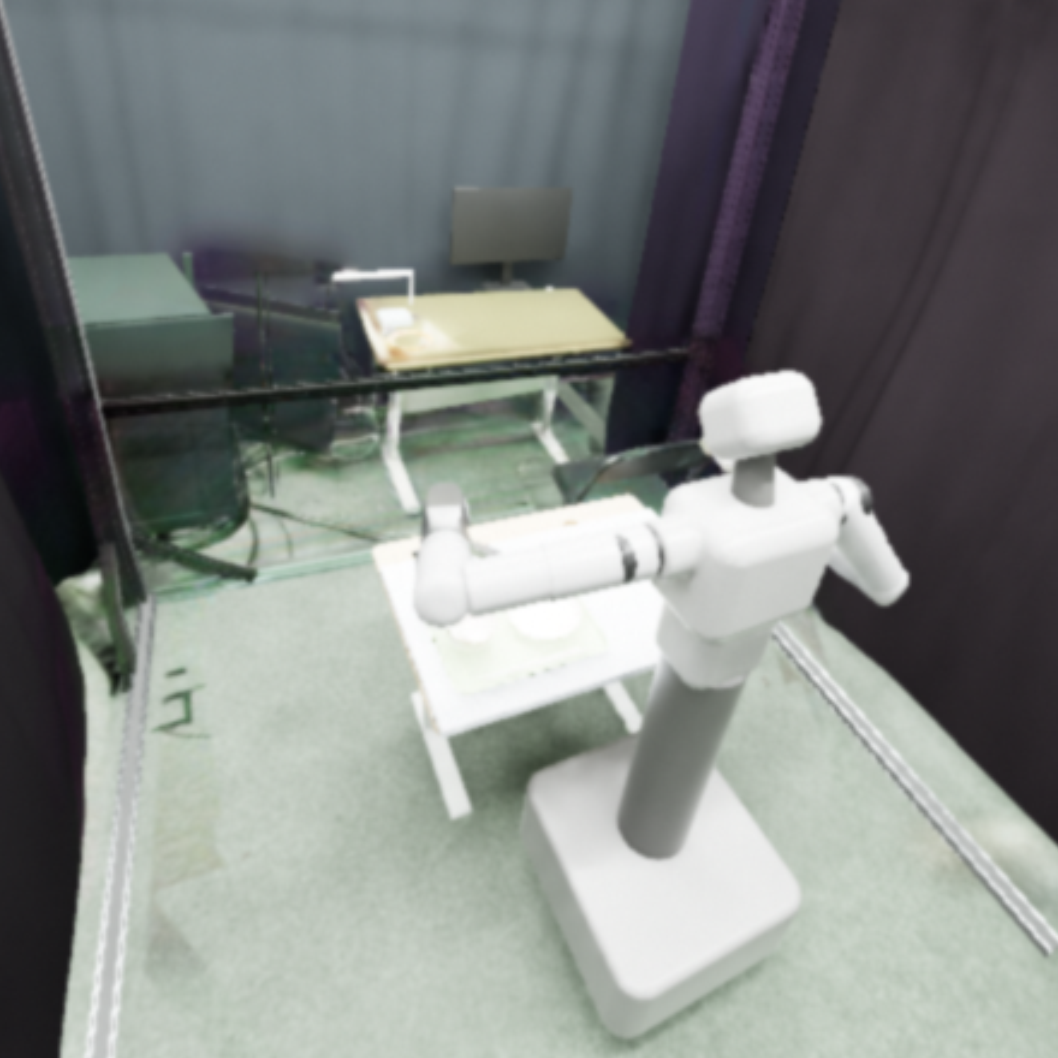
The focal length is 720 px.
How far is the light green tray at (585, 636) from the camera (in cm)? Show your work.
Physical span ≈ 38.0 cm
Edge pixels: (440, 660), (603, 632)
Apparent span = √((603 - 440)² + (660 - 632)²) = 165 px
Distance = focal length · physical span / apparent span = 720 · 38.0 / 165 = 165.8 cm
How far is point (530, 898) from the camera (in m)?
1.780
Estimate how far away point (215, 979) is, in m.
1.575
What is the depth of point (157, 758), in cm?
198.5
